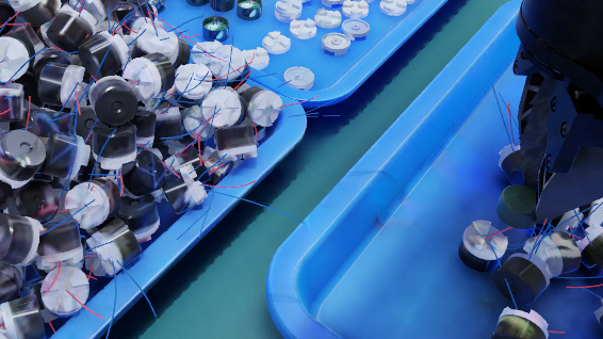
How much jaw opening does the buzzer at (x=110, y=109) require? 0.7 in
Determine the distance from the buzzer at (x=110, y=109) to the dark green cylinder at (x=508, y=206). 7.7 in
